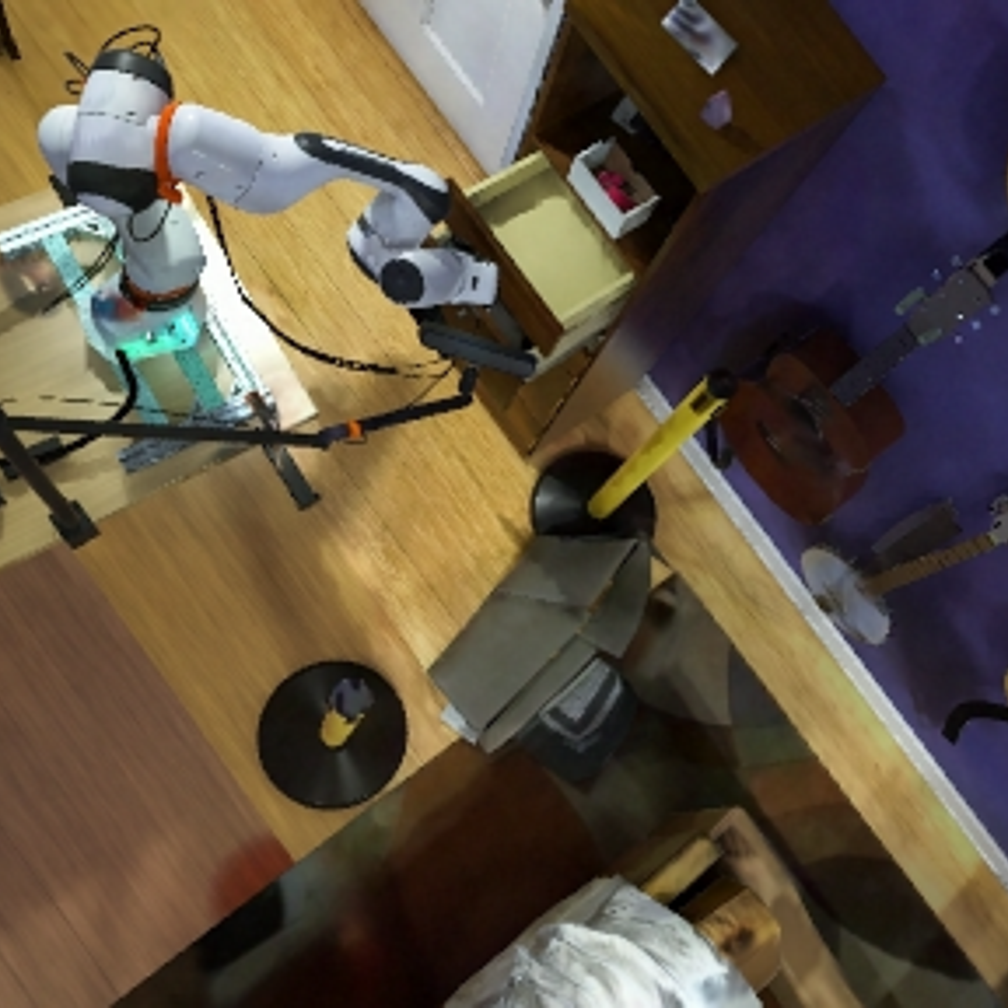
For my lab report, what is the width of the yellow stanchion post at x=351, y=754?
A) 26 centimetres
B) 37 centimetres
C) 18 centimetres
B)
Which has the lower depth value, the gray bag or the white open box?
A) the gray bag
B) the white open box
B)
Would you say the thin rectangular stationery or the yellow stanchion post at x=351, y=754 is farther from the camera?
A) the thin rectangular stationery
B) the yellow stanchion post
B)
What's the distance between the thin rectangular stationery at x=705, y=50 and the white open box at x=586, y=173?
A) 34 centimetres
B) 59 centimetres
A)
